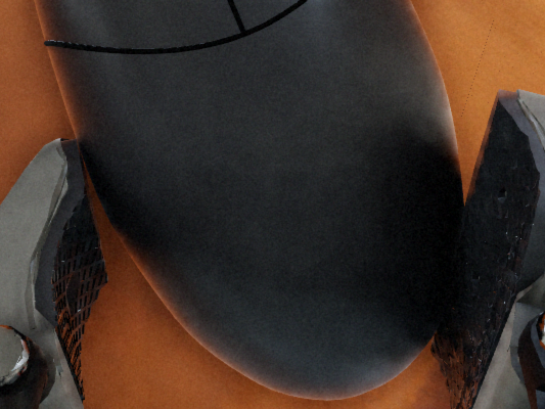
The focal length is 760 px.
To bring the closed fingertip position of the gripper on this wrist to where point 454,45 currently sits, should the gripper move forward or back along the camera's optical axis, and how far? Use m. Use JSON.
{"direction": "forward", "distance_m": 0.021}

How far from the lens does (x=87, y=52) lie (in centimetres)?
11.0

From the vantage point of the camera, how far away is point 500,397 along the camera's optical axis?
0.086 metres

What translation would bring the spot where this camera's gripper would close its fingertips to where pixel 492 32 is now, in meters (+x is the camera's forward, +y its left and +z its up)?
(0.022, -0.043, 0.025)

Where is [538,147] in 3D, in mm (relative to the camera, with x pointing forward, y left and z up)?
(89, -32, 7)

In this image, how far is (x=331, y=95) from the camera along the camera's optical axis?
0.348ft

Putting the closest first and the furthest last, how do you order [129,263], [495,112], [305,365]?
[495,112] → [305,365] → [129,263]

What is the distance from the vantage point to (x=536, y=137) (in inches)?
3.56

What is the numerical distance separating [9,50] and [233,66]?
0.061 metres

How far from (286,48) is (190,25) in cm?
1.4

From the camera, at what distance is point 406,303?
11.7cm

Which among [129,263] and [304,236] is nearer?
[304,236]

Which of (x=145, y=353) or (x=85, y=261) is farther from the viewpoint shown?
(x=145, y=353)

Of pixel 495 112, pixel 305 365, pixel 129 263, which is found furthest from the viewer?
pixel 129 263

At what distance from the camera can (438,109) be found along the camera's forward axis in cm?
11.5

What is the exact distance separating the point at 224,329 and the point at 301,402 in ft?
0.148

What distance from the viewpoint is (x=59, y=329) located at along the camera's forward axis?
0.097 meters

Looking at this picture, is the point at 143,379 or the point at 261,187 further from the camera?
the point at 143,379

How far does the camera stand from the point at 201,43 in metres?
0.105

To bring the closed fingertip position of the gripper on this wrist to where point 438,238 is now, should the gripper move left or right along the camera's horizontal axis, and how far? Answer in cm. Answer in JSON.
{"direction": "right", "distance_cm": 2.4}

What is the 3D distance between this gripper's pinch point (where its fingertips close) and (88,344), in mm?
56

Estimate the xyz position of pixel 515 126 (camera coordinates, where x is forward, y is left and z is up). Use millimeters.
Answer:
(93, -30, 10)

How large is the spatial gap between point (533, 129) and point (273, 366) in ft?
0.179

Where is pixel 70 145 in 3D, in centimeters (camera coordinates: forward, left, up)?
(11.7, 3.1, 0.9)

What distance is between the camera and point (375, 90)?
0.353ft

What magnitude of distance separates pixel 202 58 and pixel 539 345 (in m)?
0.058
